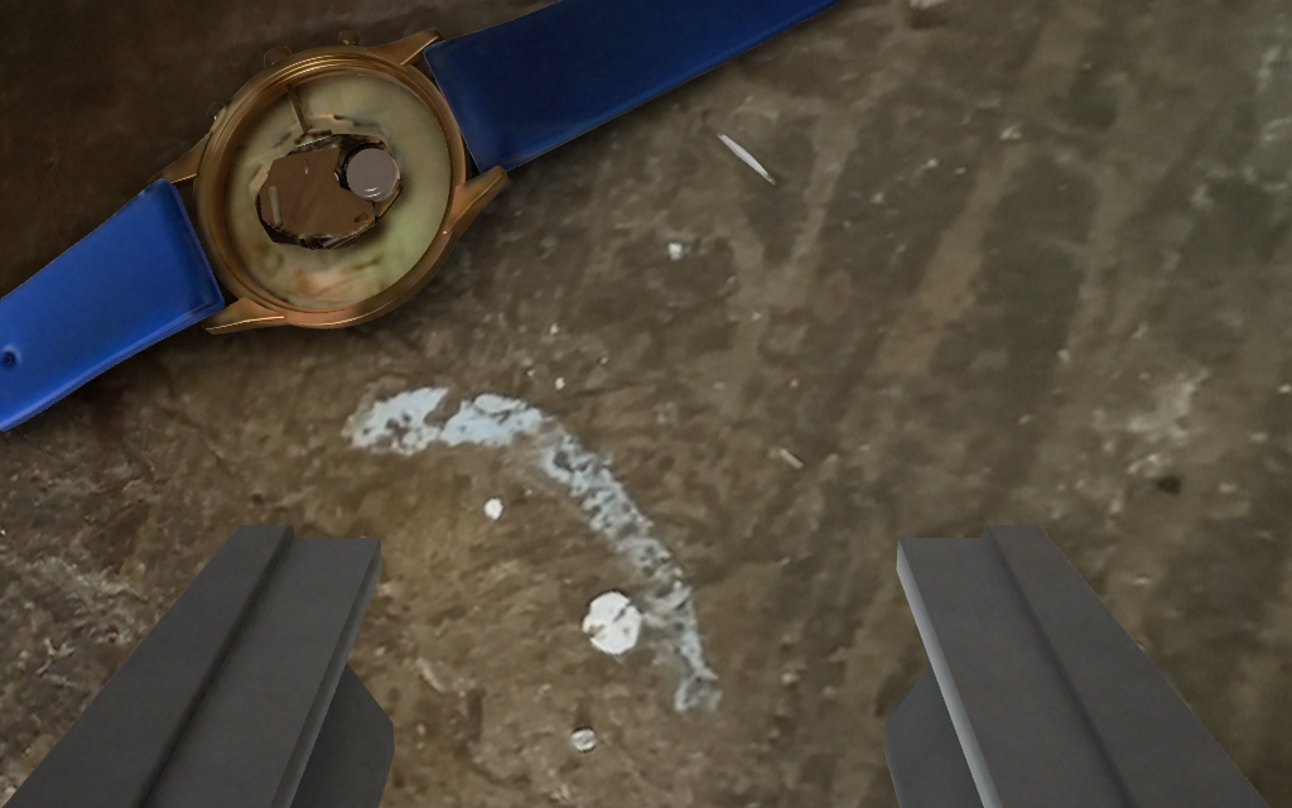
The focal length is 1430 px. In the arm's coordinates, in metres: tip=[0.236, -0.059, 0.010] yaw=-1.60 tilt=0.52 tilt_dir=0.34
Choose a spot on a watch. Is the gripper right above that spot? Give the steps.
Watch: at (297, 250)
Spot straight below the gripper: (730, 629)
Error right in the image ≈ -0.060 m
Error up in the image ≈ 0.051 m
Image right, in the arm's axes = (cos(yaw), sin(yaw)) = (cos(-1.60), sin(-1.60)) = (-0.029, -1.000)
Image up, in the arm's axes = (-sin(yaw), cos(yaw)) = (1.000, -0.029)
Move = error right × image right + error up × image up = -0.060 × (-0.029, -1.000) + 0.051 × (1.000, -0.029) = (0.053, 0.059) m
New position = tip + move = (0.236, -0.059) + (0.053, 0.059) = (0.289, 0.000) m
Length of the move = √(0.053² + 0.059²) = 0.079 m
Lined up (within 0.02 m)? 0.079 ≥ 0.02, so no
